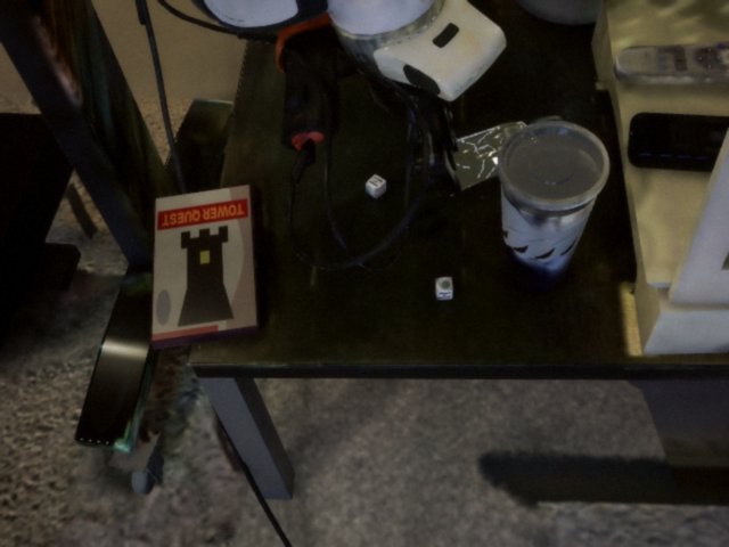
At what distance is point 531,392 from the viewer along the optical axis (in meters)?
1.18

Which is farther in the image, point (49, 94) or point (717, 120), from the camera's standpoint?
point (49, 94)

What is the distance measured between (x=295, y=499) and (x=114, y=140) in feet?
1.68

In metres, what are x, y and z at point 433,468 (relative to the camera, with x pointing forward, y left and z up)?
(1.132, -0.091, -0.258)

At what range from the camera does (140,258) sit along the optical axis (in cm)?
118.2

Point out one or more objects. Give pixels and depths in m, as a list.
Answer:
- plastic cup (549, 177): 0.700 m
- white remote (710, 59): 0.817 m
- tower quest box (222, 243): 0.871 m
- power cord (144, 10): 0.936 m

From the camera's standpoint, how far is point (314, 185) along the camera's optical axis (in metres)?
0.92

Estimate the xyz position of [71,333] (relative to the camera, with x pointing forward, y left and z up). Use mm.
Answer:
(1319, 452, -92)

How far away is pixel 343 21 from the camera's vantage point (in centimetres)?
61.3

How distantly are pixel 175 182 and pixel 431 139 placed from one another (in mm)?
689

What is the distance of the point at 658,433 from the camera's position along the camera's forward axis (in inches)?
44.70

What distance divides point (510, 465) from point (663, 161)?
0.51 metres

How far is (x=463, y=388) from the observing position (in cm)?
119.6

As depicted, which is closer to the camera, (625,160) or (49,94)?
(625,160)

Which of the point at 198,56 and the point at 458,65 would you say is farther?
the point at 198,56

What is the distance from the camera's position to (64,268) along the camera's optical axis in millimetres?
1324

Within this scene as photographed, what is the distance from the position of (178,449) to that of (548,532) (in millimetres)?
508

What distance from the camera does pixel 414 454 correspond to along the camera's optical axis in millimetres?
1146
